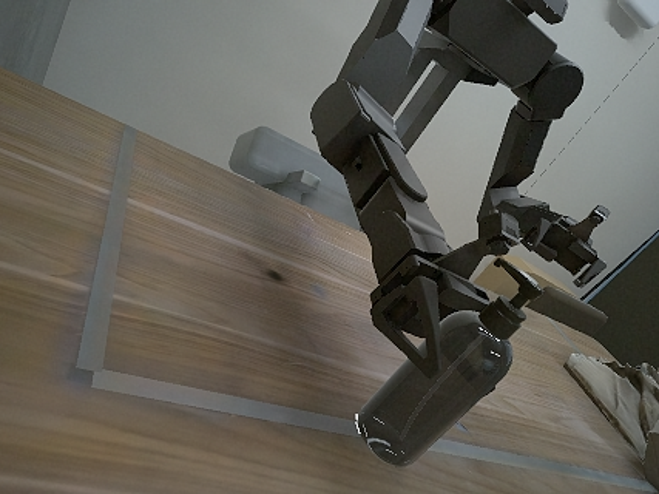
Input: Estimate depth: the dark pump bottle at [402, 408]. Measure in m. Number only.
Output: 0.41
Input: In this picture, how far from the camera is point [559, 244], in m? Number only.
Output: 0.99
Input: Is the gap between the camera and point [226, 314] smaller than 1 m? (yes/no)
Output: Yes
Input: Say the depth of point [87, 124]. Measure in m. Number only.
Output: 0.63
